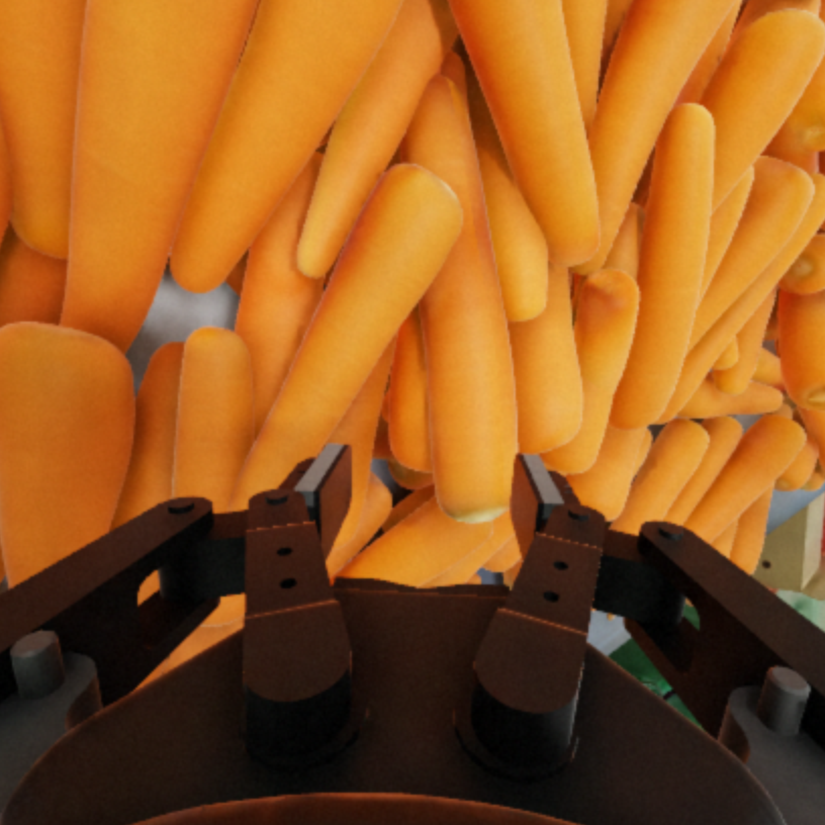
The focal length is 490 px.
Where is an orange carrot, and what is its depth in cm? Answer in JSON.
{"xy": [453, 360], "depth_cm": 21.2}
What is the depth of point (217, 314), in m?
0.275
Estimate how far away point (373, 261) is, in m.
0.191
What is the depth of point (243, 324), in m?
0.222
